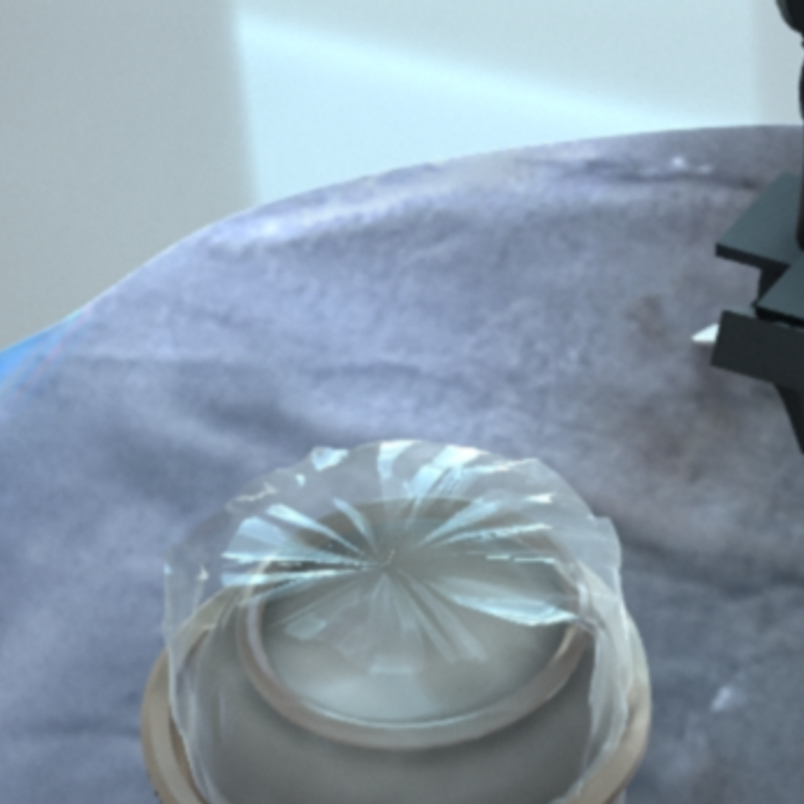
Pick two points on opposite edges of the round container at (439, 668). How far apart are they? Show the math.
True size ≈ 18.4 cm
Edges: (148, 683), (648, 683)
Size in pixels = 648 − 148 = 500 px
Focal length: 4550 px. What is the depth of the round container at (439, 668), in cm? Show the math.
Distance from the camera = focal length × true size / size in pixels = 4550 × 18.4 / 500 = 167.4 cm
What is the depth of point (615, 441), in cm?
189.9
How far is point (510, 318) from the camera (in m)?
1.961
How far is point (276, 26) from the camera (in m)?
3.118
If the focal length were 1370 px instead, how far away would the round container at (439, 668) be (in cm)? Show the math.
Distance from the camera = focal length × true size / size in pixels = 1370 × 18.4 / 500 = 50.4 cm
